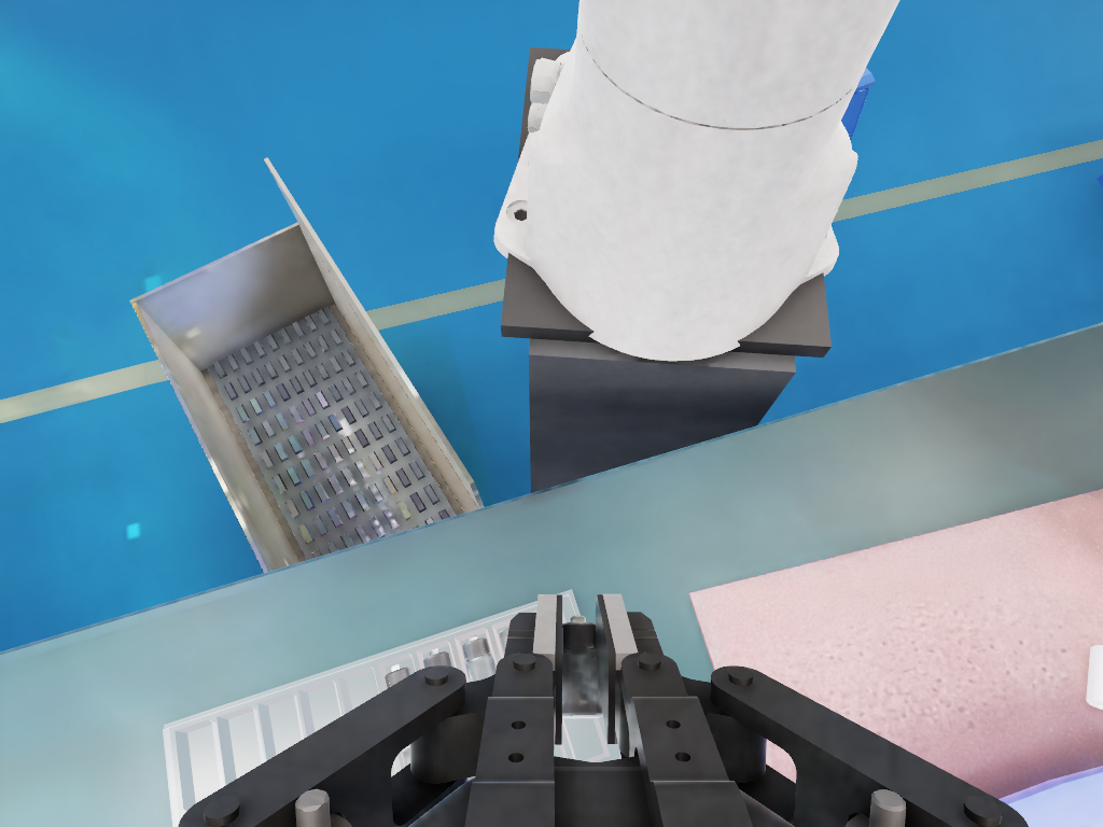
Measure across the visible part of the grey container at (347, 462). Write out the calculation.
Real size ≈ 15.5 cm
Edge pixels: (263, 476), (392, 409)
Size in pixels = √((392 − 263)² + (476 − 409)²) = 145 px
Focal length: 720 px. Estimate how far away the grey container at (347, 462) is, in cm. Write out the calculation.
Depth = focal length × real size / size in pixels = 720 × 15.5 / 145 = 77.0 cm
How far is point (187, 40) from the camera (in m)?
1.509
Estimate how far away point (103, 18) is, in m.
1.530
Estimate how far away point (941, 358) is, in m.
1.240
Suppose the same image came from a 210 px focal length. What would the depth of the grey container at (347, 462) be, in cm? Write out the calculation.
Depth = focal length × real size / size in pixels = 210 × 15.5 / 145 = 22.4 cm
